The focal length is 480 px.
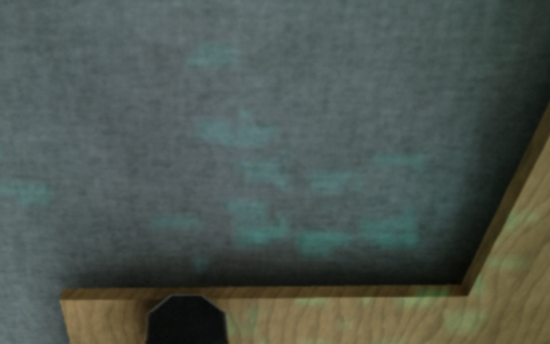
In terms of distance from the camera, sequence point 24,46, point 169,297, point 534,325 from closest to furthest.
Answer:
point 24,46
point 169,297
point 534,325

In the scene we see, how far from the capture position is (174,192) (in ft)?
0.49

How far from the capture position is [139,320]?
154 millimetres

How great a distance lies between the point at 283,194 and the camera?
0.514ft

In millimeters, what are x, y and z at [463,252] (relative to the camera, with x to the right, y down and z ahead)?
(61, 27, 178)

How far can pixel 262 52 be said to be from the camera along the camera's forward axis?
136 millimetres

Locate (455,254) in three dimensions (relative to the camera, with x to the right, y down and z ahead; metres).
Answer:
(0.059, 0.028, 0.178)

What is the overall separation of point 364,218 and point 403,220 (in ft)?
0.04

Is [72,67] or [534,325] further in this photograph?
[534,325]

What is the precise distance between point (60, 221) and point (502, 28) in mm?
141

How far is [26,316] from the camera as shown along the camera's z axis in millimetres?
168

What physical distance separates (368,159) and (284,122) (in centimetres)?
2.9

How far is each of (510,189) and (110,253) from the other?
0.398 feet

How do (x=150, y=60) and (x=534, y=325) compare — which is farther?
(x=534, y=325)

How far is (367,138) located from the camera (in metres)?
0.15

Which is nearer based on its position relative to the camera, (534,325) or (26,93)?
(26,93)

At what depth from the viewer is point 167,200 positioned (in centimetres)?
15.1

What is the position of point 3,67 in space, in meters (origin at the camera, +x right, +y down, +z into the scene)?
(-0.076, -0.030, 0.124)

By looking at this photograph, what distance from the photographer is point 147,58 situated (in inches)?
5.14

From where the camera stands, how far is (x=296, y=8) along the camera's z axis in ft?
0.43

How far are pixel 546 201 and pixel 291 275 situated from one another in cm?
7.7

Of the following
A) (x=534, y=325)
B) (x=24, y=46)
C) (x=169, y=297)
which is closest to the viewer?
(x=24, y=46)
